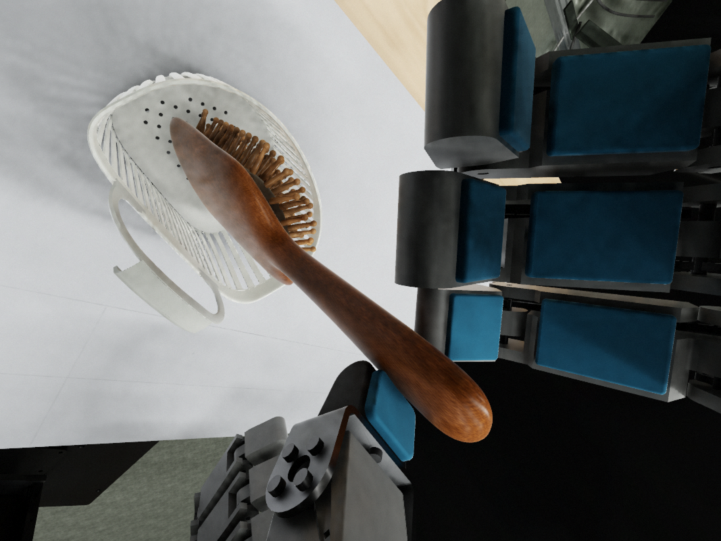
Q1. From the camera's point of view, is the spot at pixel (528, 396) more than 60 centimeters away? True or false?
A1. True.

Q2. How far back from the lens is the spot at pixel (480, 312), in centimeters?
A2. About 10.9 centimeters.

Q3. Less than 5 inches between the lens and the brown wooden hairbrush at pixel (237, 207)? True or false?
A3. False.

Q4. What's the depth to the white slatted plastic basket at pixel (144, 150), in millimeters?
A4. About 219 millimeters.

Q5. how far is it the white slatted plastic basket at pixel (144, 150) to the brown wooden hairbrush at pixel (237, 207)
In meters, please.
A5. About 0.127 meters.

